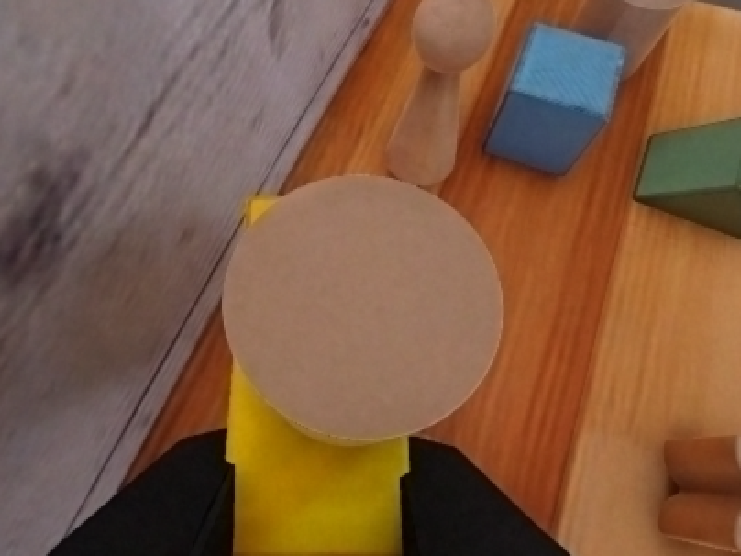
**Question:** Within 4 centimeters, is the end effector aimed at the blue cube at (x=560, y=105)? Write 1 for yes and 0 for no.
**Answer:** 0

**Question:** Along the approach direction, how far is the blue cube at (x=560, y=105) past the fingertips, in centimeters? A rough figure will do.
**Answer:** About 6 centimeters

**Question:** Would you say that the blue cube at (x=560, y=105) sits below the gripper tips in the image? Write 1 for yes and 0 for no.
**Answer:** 0

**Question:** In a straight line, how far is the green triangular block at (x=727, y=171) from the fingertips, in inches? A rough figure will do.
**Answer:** About 6 inches

